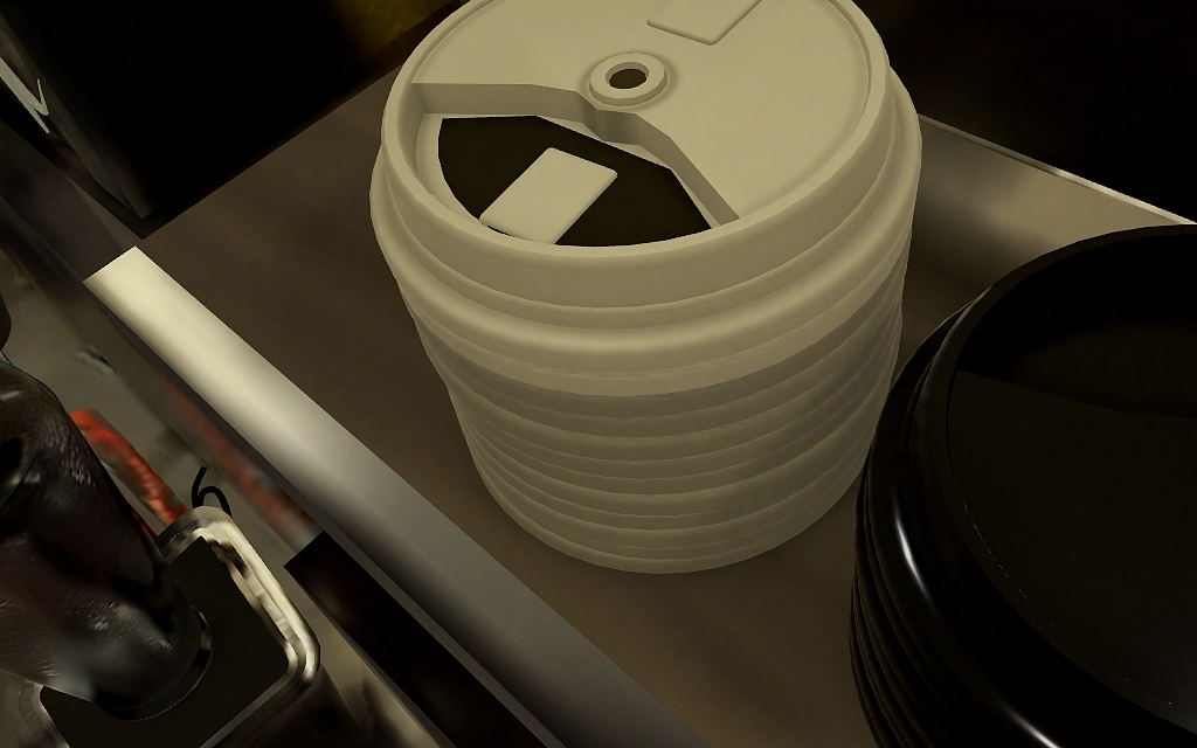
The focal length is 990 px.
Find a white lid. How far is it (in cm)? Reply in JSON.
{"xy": [770, 168], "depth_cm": 14.2}
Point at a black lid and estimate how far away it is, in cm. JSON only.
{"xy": [912, 685], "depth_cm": 13.7}
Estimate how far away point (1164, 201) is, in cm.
23.6
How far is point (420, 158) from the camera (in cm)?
16.5
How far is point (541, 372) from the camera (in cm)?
14.9
